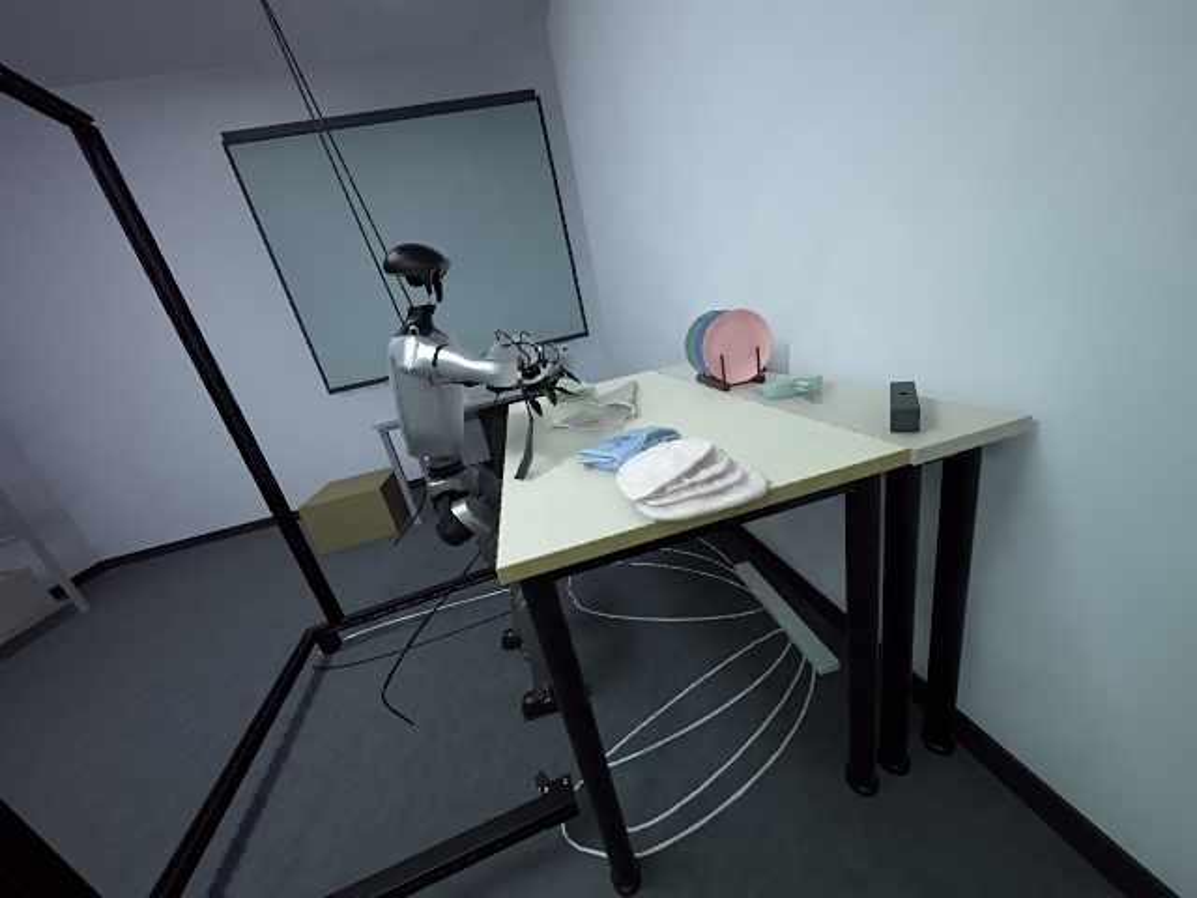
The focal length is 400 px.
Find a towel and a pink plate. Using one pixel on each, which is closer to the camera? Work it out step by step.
Towel: pixel (677, 468), depth ≈ 56.6 cm
Pink plate: pixel (749, 332), depth ≈ 112.2 cm
Depths: 56.6 < 112.2
Answer: towel
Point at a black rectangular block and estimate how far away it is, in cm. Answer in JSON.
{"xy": [900, 418], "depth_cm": 63.5}
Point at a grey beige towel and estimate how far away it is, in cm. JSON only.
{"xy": [612, 408], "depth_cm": 117.4}
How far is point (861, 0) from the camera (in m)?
0.706
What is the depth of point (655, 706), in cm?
112.7
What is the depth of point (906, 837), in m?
0.774
